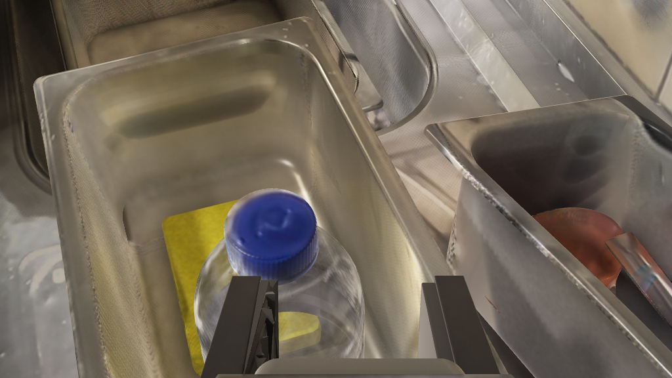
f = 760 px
What's the camera depth reading for point x=402, y=191?
Approx. 39.9 cm

If I drew a straight line from point x=99, y=338 to point x=600, y=157, how long would it be?
Approx. 35.3 cm

How far does the camera sit from point x=154, y=310?
Approx. 46.4 cm

What's the distance from my viewpoint to point x=600, y=157?
Approx. 52.7 cm

Would point x=90, y=46 be more than 170 cm from the camera in this shot? Return a boolean.
False

Compare the depth of point x=91, y=342 and point x=336, y=106; which is closer to the camera?
Point x=91, y=342

